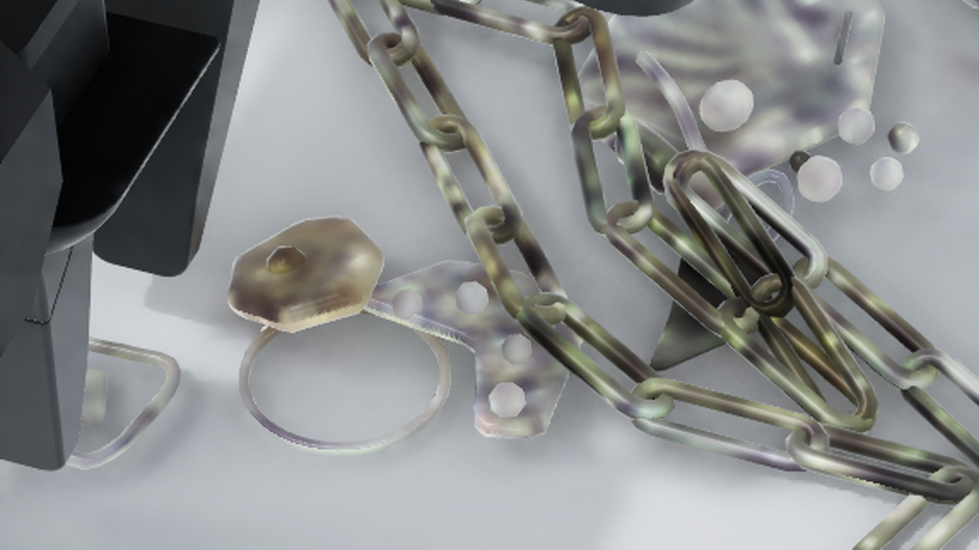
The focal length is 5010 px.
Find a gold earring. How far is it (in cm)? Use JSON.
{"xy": [304, 269], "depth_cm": 53.7}
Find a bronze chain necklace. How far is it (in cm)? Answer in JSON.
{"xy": [754, 308], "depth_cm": 53.4}
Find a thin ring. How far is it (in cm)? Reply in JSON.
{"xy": [260, 345], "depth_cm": 53.7}
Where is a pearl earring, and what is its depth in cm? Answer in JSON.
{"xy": [732, 105], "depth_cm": 55.4}
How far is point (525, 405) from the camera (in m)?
0.526
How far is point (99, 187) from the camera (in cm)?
44.2
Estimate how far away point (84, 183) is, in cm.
44.2
